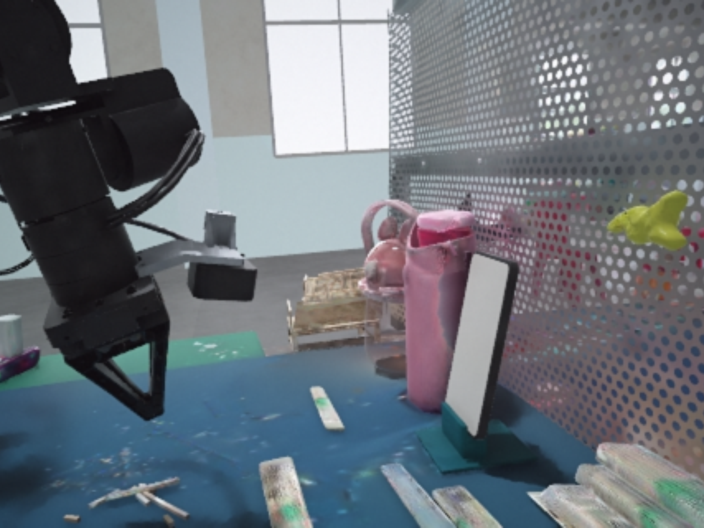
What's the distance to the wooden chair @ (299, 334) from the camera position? 29.7 inches
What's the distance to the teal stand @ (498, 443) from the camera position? 18.4 inches
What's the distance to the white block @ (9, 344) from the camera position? 27.6 inches
